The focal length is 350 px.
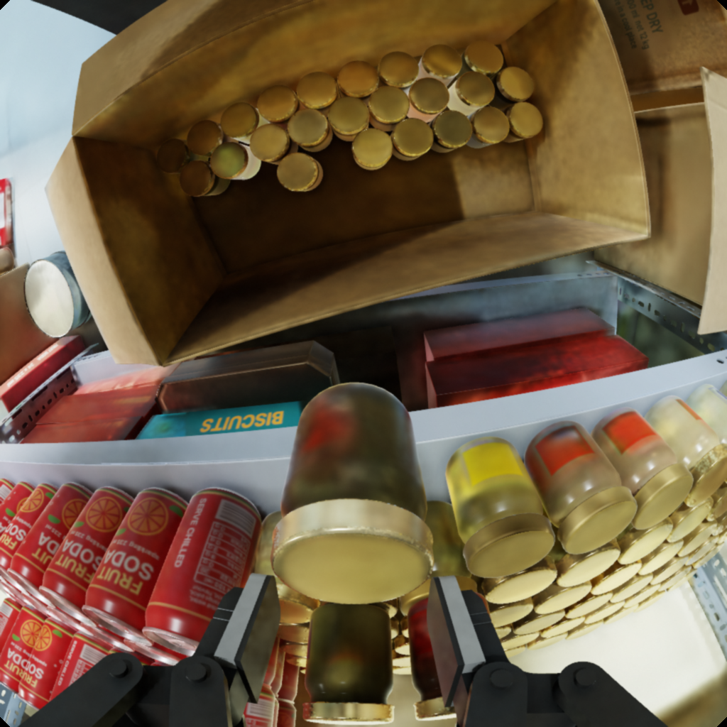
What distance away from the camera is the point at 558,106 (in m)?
0.294

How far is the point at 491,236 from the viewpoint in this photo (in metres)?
0.354

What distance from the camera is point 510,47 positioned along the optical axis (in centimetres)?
32.1

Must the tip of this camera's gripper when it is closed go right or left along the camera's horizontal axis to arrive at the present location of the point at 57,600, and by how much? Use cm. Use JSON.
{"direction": "left", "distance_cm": 23.4}

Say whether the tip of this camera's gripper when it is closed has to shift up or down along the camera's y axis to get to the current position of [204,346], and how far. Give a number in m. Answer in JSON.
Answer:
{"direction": "up", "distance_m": 0.091}

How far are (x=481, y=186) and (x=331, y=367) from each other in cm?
34.9

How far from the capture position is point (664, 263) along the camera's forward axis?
0.328 metres

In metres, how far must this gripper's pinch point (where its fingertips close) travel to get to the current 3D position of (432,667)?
0.100

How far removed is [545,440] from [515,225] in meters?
0.297

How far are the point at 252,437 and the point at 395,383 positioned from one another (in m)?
0.218

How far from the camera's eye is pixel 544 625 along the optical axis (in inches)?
8.89

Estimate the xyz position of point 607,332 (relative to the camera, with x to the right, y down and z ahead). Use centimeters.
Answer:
(32.7, -4.1, 38.8)

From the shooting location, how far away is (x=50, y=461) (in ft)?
0.784

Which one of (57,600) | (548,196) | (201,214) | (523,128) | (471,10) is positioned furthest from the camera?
(201,214)

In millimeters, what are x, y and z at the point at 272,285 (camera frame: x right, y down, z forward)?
(-109, -93, 401)

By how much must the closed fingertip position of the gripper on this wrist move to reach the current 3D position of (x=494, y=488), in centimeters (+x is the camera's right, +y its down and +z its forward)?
(7.3, -0.8, 7.9)

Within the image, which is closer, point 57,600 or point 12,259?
point 57,600

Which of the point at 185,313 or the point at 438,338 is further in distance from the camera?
the point at 438,338

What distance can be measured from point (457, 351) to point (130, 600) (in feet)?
1.309

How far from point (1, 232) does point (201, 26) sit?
68.8cm

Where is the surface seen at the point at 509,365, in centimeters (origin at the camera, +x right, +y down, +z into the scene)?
(16.4, 0.3, 36.9)

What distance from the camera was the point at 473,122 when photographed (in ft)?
1.141

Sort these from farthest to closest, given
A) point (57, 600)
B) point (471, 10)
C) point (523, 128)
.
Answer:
point (523, 128) → point (471, 10) → point (57, 600)

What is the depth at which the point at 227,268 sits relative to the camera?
1.672ft

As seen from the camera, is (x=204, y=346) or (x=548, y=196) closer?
(x=204, y=346)

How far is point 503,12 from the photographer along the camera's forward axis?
0.731 feet

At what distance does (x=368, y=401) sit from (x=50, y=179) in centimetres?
43.6
